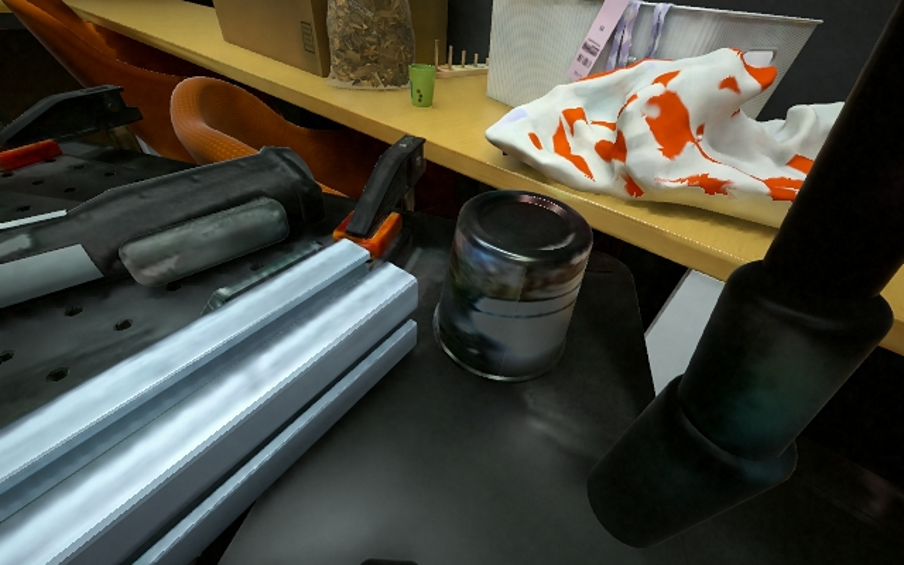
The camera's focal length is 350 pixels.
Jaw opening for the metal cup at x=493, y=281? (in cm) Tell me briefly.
It's about 5 cm across.

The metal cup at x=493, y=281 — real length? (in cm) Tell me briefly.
That's around 9 cm.

